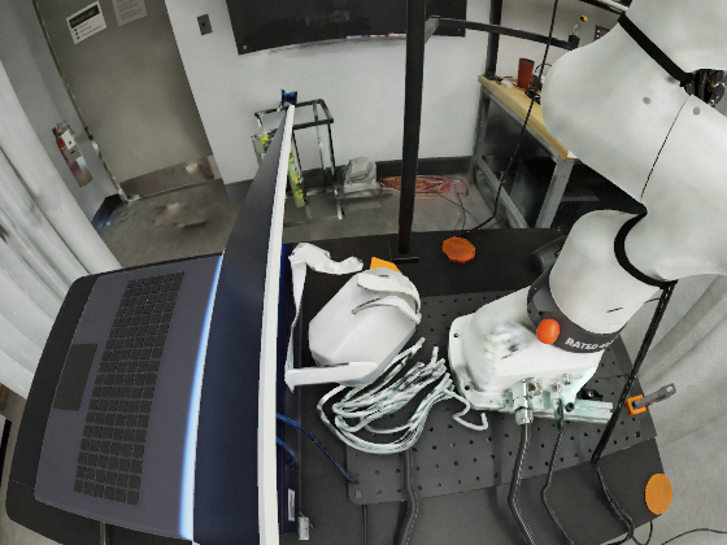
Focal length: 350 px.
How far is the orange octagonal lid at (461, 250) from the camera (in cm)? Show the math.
True span ≈ 6.4 cm
Edges: (442, 246), (475, 254)
Span in pixels = sqrt((475 - 442)^2 + (254 - 246)^2) = 34 px
Depth = focal length * true span / span in pixels = 350 * 6.4 / 34 = 65.9 cm
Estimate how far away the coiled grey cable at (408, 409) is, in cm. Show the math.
True span ≈ 15.6 cm
Edges: (348, 444), (452, 384)
Span in pixels = sqrt((452 - 348)^2 + (444 - 384)^2) = 120 px
Depth = focal length * true span / span in pixels = 350 * 15.6 / 120 = 45.5 cm
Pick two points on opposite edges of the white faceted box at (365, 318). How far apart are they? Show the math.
True span ≈ 16.7 cm
Edges: (293, 317), (420, 320)
Span in pixels = sqrt((420 - 293)^2 + (320 - 317)^2) = 127 px
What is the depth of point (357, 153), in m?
2.040
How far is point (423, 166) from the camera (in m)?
2.142
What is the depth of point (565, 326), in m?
0.319
